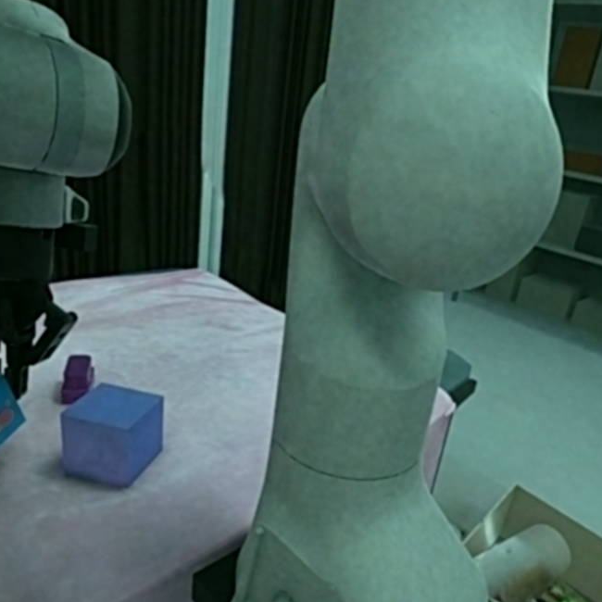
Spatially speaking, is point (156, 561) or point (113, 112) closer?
point (113, 112)

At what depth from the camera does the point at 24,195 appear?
0.49 m

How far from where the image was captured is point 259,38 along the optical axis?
4.411ft

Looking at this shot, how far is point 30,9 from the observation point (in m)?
0.47

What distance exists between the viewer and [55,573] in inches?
17.40

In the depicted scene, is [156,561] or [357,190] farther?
[156,561]

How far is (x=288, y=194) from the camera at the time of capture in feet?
5.17

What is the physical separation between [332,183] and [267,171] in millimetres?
1286

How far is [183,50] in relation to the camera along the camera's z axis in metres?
1.23

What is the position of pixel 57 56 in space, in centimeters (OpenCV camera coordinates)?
(-16.7, -16.8, 41.2)

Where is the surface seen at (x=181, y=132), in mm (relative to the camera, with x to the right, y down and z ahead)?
(-257, -369, 1280)

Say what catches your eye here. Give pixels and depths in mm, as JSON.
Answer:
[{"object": "blue-purple cube", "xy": [125, 431], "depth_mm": 520}]

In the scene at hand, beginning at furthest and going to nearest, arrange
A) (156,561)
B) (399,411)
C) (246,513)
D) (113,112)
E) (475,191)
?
(246,513), (156,561), (113,112), (399,411), (475,191)

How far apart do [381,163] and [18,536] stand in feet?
1.49

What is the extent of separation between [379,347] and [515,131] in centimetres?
15.2

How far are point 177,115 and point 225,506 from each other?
0.97 metres

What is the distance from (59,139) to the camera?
41.7 centimetres

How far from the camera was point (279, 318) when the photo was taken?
101.4cm
